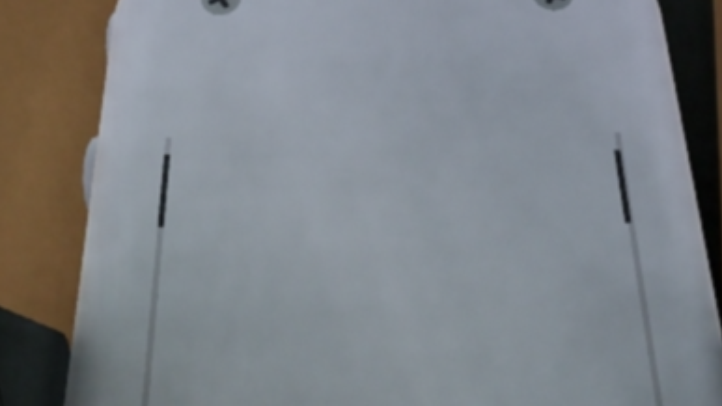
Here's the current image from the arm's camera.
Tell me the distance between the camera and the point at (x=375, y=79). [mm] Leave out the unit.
80
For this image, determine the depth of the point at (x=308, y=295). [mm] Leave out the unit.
71
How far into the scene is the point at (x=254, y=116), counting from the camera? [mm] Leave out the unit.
78
